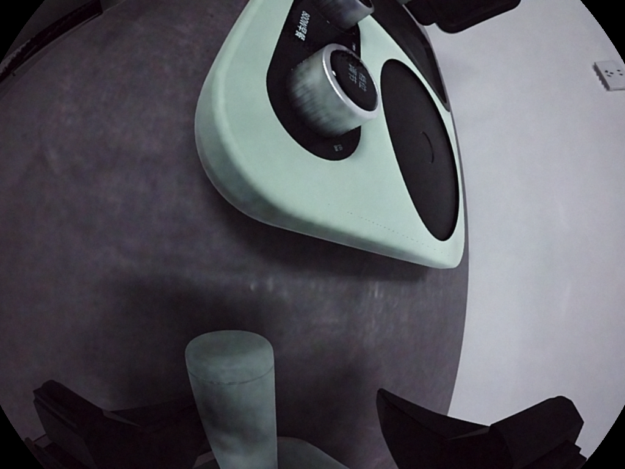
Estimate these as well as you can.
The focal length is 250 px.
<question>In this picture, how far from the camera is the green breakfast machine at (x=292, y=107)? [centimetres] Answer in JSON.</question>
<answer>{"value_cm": 7.8}</answer>
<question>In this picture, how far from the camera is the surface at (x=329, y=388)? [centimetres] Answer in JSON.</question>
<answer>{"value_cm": 15.7}</answer>
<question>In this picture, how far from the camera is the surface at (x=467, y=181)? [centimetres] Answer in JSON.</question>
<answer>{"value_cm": 47.7}</answer>
